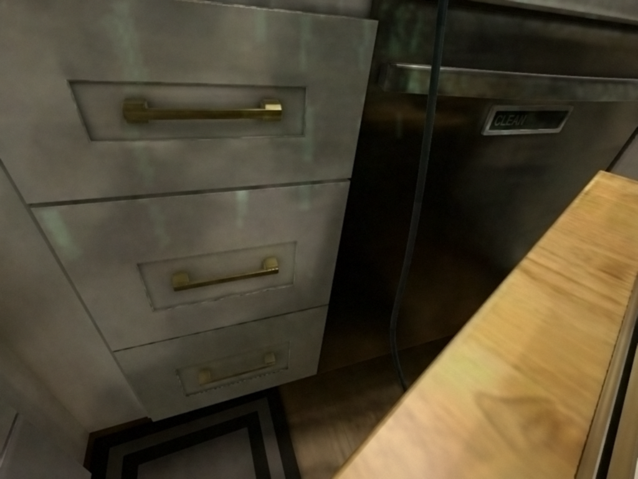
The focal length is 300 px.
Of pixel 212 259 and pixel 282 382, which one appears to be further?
pixel 282 382

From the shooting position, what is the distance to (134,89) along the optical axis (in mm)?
287

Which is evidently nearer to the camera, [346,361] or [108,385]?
[108,385]

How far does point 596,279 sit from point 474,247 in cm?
44.0

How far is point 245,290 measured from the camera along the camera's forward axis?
50.1cm

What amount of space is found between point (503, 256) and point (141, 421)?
0.973 meters

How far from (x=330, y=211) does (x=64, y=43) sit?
326 millimetres

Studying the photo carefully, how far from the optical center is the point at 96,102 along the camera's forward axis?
0.283m

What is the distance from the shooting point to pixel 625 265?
0.248 meters

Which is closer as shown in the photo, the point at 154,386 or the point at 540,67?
the point at 540,67

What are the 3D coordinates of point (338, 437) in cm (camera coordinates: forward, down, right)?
(77.2, 50.2, 4.8)

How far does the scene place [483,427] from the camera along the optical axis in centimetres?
14.0

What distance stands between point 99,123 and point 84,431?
645mm

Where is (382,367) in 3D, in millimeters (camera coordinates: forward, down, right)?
(935, 392, 195)

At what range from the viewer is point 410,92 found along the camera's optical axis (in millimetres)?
352

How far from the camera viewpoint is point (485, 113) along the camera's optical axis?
0.442 metres

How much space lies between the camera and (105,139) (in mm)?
304
